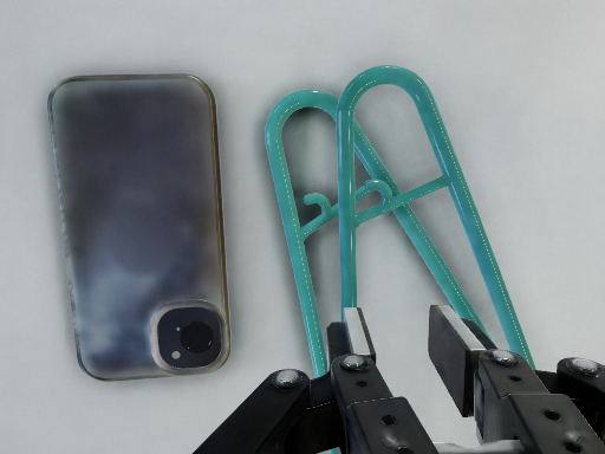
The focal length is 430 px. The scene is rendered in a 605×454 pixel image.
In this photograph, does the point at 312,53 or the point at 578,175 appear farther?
the point at 578,175

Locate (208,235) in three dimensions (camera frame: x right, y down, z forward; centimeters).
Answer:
(-4.7, 0.4, 21.6)

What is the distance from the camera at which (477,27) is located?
22.4 cm

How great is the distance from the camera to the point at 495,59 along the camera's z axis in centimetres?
22.7

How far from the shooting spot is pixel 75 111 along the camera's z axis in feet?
0.661

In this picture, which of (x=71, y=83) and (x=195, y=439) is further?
(x=195, y=439)

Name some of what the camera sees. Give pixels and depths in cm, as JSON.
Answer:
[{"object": "dark grey phone", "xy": [157, 244], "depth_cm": 21.4}, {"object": "green hanger", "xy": [516, 344], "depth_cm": 21.9}]

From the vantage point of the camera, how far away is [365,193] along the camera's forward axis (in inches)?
8.77

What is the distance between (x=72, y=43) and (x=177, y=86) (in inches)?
2.21

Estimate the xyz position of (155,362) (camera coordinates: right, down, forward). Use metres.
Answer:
(-0.076, 0.070, 0.222)

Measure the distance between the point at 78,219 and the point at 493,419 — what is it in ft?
0.635

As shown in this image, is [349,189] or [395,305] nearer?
[349,189]

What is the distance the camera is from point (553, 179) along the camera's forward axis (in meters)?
0.240

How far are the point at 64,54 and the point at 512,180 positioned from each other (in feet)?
0.788

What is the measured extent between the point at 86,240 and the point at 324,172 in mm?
124

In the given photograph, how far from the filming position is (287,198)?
0.217m

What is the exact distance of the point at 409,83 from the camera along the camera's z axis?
19.5 centimetres

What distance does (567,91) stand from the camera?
0.234m
